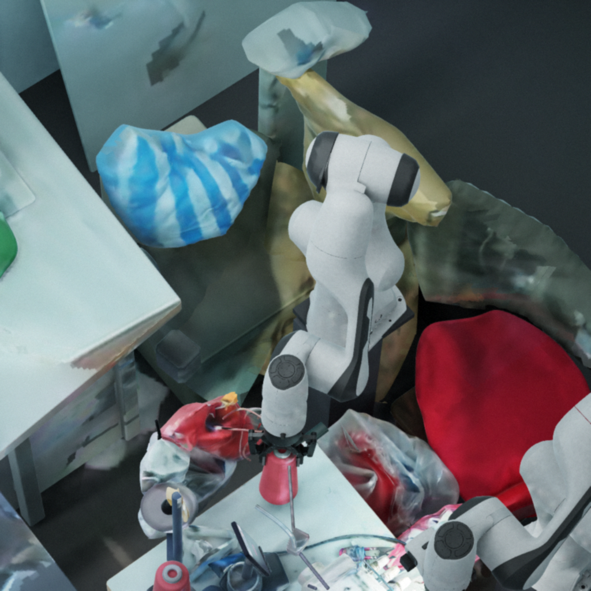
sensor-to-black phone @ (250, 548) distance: 419 centimeters
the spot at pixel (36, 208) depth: 482 centimeters
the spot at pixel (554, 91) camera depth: 586 centimeters
